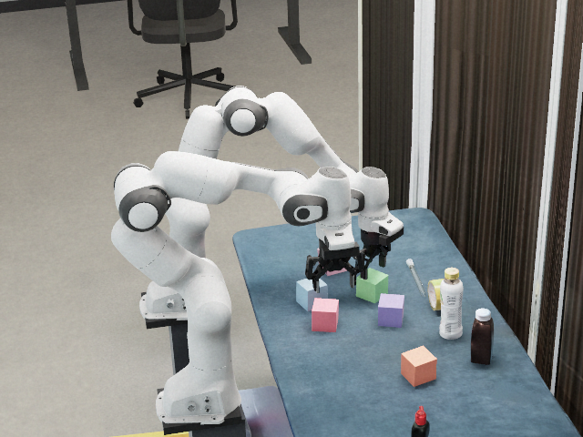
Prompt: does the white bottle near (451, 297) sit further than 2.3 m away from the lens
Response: yes

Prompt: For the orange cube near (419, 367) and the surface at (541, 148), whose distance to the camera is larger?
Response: the surface at (541, 148)

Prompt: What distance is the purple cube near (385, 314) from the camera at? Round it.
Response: 3.3 m

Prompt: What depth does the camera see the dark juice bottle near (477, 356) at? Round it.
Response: 3.2 m

